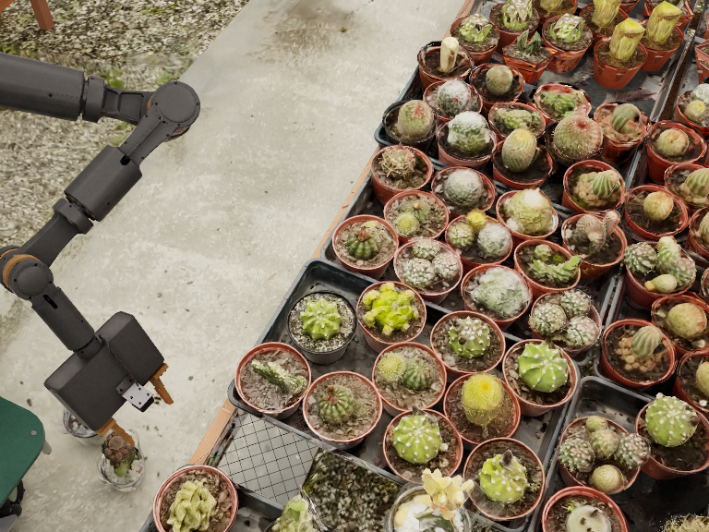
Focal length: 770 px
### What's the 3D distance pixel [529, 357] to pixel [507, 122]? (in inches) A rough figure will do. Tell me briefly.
It comes to 18 inches.

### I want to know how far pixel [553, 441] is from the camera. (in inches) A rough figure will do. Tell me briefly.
Roughly 40 inches from the viewpoint.

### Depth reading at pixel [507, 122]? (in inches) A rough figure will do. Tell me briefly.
Looks like 51 inches.

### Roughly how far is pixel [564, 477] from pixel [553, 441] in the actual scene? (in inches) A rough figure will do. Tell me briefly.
Roughly 2 inches.

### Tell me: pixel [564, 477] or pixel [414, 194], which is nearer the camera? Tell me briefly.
Pixel [564, 477] is the nearer one.

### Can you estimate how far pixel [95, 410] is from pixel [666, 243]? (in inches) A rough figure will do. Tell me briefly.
Somewhere around 34 inches.

